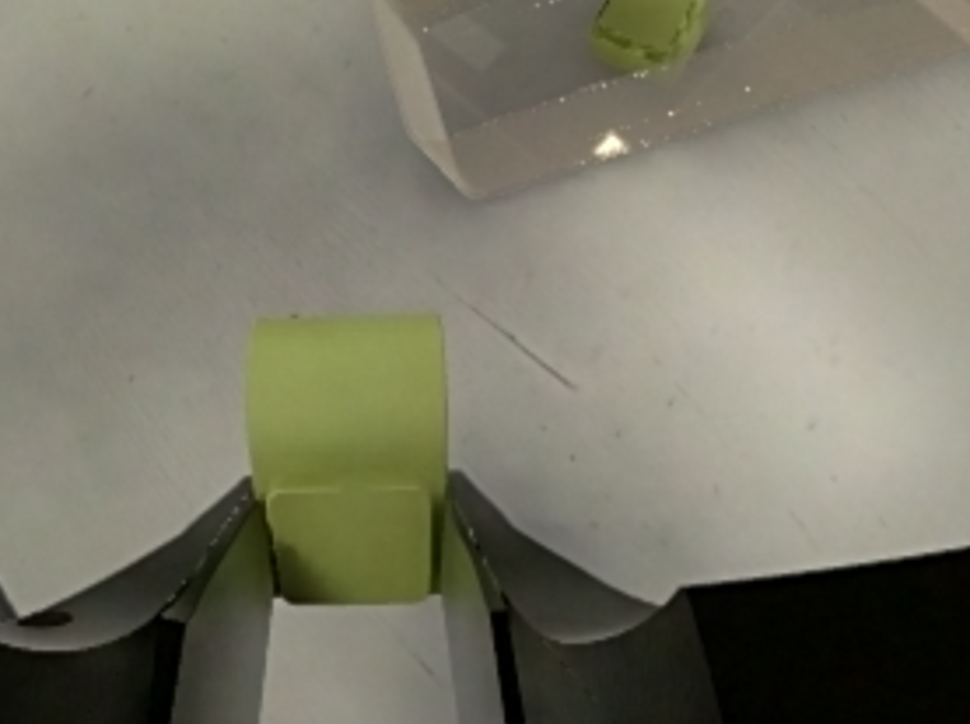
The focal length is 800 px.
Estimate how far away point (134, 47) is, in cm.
35.2
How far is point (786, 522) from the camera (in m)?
0.24
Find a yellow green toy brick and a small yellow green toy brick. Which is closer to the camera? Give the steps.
Yellow green toy brick: pixel (316, 442), depth: about 12.6 cm
Small yellow green toy brick: pixel (642, 36), depth: about 24.2 cm
Compare the depths: 12.6 < 24.2
Closer to the camera: yellow green toy brick
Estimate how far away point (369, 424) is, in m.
0.13
